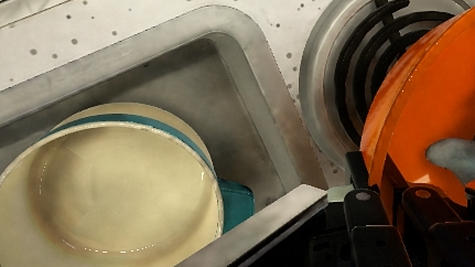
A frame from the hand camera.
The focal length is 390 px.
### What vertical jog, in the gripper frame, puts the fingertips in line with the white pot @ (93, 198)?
2.4 in down.

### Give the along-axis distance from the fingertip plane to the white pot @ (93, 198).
3.6 in forward.

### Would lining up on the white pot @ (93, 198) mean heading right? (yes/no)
No.

